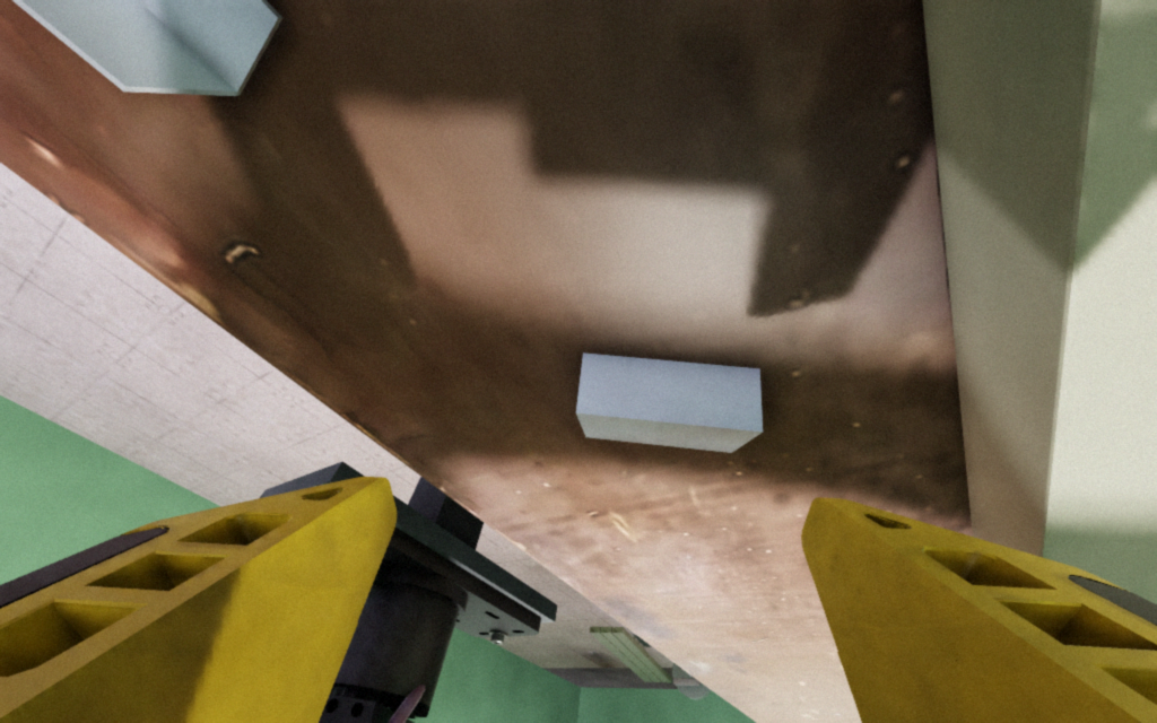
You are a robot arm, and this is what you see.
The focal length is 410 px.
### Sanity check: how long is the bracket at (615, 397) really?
5.5 centimetres.

